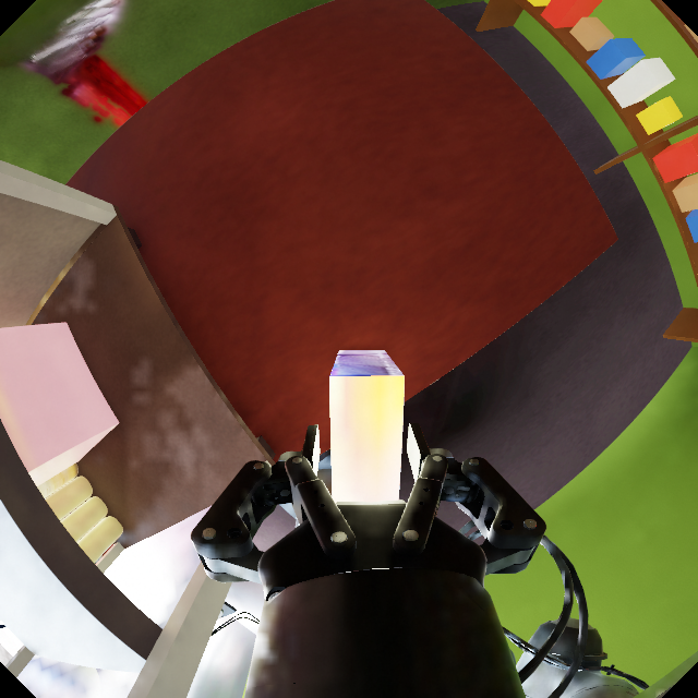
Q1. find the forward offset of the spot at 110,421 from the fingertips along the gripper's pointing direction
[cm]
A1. 4.6 cm.

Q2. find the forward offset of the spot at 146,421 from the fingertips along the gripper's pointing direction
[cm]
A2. 5.7 cm.

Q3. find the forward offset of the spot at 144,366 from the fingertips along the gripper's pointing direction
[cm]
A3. 6.6 cm.

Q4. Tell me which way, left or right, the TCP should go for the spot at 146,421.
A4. Left.

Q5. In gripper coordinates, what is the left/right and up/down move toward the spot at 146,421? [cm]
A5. Left by 20.5 cm, down by 3.2 cm.

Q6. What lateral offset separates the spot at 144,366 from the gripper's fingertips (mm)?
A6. Left by 199 mm.

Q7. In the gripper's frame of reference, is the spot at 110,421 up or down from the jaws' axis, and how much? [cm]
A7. Down by 3.1 cm.

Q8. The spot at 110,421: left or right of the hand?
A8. Left.

